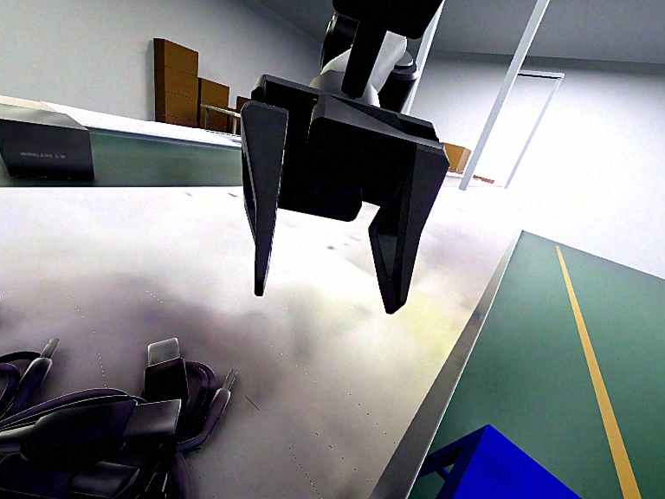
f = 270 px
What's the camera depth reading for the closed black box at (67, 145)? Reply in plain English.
From the viewpoint of this photo, the closed black box at (67, 145) is 30.6 centimetres away.
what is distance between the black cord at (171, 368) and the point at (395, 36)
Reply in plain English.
The actual distance between the black cord at (171, 368) and the point at (395, 36) is close to 24.4 centimetres.
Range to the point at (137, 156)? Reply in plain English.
The distance from the camera to the point at (137, 156) is 49.6 centimetres.
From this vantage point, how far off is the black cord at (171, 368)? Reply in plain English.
From the viewpoint of this photo, the black cord at (171, 368) is 11.8 centimetres away.
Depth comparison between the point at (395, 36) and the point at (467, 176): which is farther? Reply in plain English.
Looking at the point at (395, 36) and the point at (467, 176), the one further back is the point at (467, 176).
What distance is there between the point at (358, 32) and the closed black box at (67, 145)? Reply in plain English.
The closed black box at (67, 145) lies at a distance from the point at (358, 32) of about 35.6 centimetres.
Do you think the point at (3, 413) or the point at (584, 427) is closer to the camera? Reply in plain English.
Looking at the point at (3, 413) and the point at (584, 427), the camera sits closer to the point at (3, 413).
